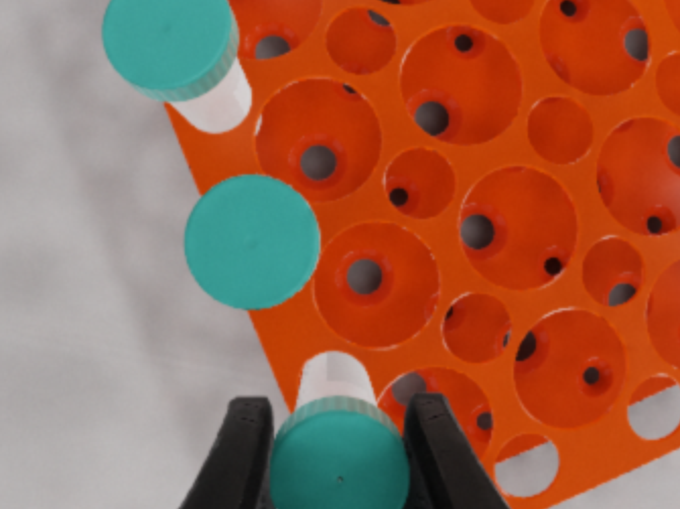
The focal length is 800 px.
Input: What is the distance between the camera and point x=82, y=80 (inches)? Round it.
Output: 9 inches.
Input: What is the distance between the camera and the orange test tube rack seen at x=573, y=124 (inches)? Round it.
Output: 9 inches.
Input: What is the distance between the camera and point x=400, y=195 (inches)? Round it.
Output: 9 inches.
Input: What is the distance between the camera and point x=569, y=57 (inches)? Round it.
Output: 9 inches.
Input: What is the distance between the camera and point x=678, y=57 (inches)? Round it.
Output: 9 inches.
